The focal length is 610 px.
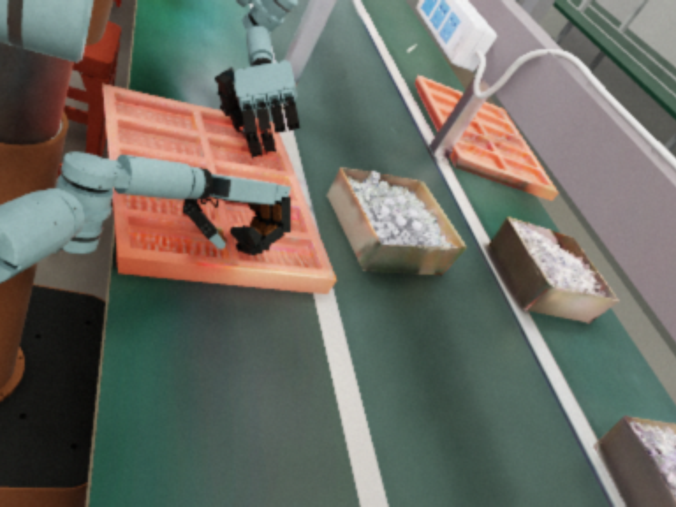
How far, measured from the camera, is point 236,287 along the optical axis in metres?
0.915

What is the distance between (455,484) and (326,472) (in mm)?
203

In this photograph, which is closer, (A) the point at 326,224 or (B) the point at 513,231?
(A) the point at 326,224

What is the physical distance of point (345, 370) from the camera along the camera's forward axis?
35.27 inches

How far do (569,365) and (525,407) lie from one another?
19.1 cm

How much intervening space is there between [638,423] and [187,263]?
29.34 inches

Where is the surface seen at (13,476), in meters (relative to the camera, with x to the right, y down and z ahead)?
(-0.557, 0.382, 1.027)

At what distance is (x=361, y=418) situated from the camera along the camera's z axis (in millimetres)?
845

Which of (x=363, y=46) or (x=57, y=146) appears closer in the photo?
(x=57, y=146)

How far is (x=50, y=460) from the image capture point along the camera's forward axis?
1074 mm

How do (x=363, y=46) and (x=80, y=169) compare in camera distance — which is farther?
(x=363, y=46)

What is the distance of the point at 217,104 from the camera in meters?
1.280

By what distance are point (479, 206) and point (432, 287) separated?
0.408m

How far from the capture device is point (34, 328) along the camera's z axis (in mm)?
1246

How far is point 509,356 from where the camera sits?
1123 millimetres

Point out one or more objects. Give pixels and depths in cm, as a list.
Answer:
- grey upright post (467, 101): 150.8 cm
- cardboard box (352, 208): 114.3 cm

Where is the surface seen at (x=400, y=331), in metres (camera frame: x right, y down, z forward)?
(0.104, 0.131, 1.031)

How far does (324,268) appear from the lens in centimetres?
98.7
